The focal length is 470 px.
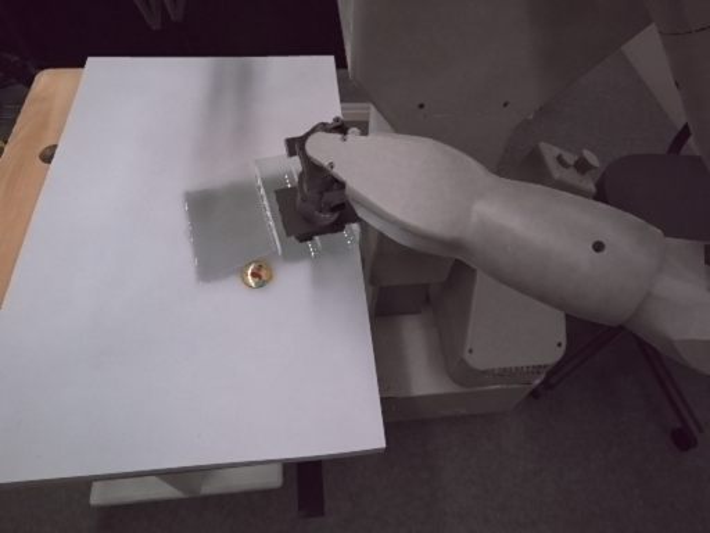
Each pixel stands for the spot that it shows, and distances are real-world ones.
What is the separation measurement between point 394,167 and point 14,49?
2.049 m

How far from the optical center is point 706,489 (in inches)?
45.40

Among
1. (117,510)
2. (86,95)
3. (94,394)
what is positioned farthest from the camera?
(117,510)

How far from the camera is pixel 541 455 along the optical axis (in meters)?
1.173

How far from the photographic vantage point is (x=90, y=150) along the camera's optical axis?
2.641 feet

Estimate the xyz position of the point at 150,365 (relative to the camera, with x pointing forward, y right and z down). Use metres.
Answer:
(0.603, -0.262, 0.127)

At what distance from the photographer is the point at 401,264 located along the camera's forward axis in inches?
33.86

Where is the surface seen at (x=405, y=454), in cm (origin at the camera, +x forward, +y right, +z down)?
(115.5, 12.4, 46.1)

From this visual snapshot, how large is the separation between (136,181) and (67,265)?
7.00 inches

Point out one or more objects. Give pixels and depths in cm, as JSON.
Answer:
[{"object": "yellow round cartoon badge", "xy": [261, 271], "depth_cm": 68.3}]

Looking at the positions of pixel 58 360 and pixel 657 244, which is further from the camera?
pixel 58 360

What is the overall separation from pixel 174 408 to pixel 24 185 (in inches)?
19.50

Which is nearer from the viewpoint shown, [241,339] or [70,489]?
[241,339]

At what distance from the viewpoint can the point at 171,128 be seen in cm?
84.7

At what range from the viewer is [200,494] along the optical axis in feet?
3.441

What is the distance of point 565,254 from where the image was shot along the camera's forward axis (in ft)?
1.308

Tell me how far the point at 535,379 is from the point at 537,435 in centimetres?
29.2

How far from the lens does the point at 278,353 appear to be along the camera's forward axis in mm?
623
